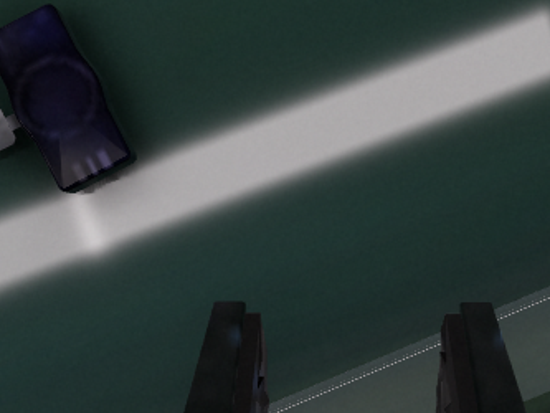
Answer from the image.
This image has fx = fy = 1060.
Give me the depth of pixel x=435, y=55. 208 mm.
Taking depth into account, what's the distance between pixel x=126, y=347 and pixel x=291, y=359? 32 mm.
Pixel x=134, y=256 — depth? 209 mm.
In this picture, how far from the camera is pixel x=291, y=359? 207 mm.
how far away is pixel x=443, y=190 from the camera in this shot 207 mm.
